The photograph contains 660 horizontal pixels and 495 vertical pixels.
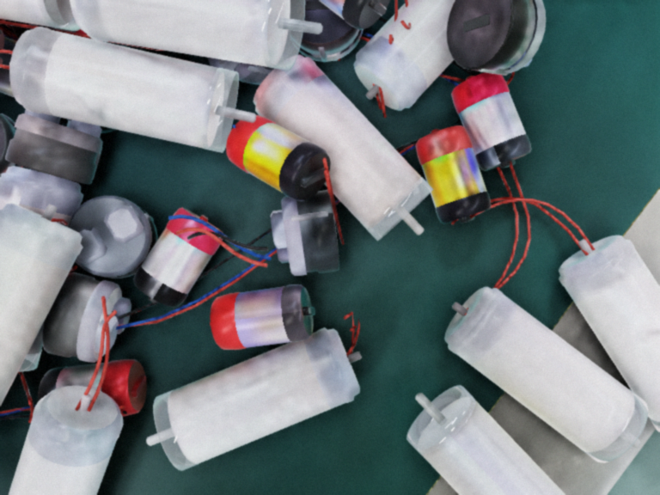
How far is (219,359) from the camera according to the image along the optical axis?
0.18 meters

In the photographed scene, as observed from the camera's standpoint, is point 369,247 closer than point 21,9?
No

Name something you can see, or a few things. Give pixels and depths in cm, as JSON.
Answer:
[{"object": "wired tube assembly", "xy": [317, 376], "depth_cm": 15.9}]

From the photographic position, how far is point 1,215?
0.14 metres

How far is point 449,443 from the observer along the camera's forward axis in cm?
15.7

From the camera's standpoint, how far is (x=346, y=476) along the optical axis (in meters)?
0.18

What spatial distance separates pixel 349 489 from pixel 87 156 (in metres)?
0.12

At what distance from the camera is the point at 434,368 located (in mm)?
180

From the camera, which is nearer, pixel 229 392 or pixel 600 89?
pixel 229 392

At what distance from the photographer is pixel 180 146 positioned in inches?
7.14

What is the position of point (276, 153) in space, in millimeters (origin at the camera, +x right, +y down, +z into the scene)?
(-13, -23, 154)

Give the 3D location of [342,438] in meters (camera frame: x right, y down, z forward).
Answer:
(0.004, 0.054, 0.179)

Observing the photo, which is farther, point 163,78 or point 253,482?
point 253,482

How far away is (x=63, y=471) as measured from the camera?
146 mm

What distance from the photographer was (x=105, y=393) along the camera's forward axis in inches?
6.39

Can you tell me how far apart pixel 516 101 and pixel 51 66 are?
124mm

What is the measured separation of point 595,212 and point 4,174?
16.2 centimetres

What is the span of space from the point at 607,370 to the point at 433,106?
0.09m
